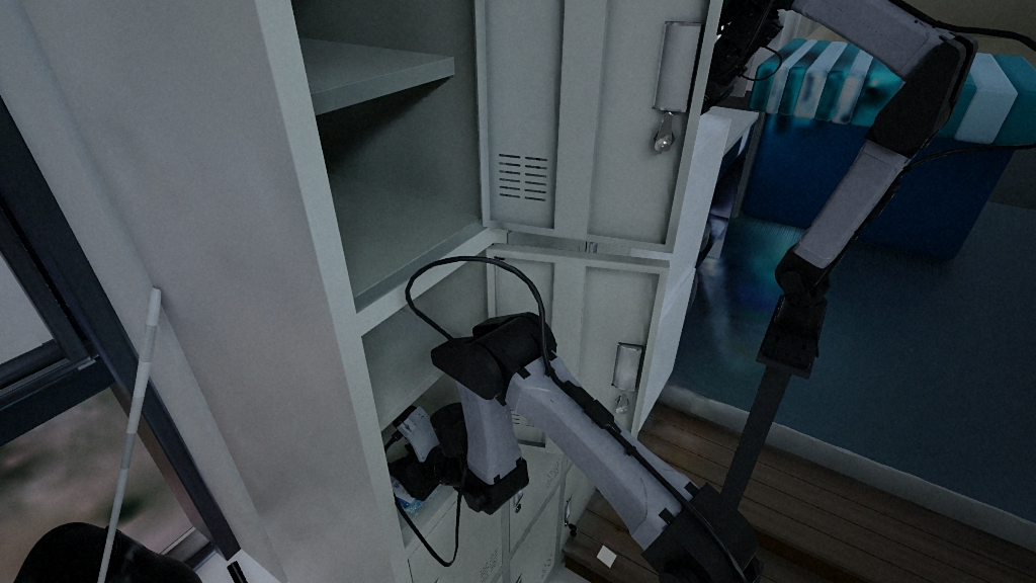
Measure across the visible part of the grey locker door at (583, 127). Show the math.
Physical span ≈ 25.8 cm
Edge pixels: (479, 127), (697, 127)
Span in pixels = 697 − 479 = 218 px
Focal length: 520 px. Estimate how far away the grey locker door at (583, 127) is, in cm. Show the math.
Distance = focal length × physical span ÷ span in pixels = 520 × 25.8 ÷ 218 = 61.5 cm
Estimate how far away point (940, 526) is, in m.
1.662
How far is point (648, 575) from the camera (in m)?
1.631
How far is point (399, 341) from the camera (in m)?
0.892
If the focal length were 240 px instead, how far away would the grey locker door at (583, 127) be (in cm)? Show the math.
Distance = focal length × physical span ÷ span in pixels = 240 × 25.8 ÷ 218 = 28.4 cm
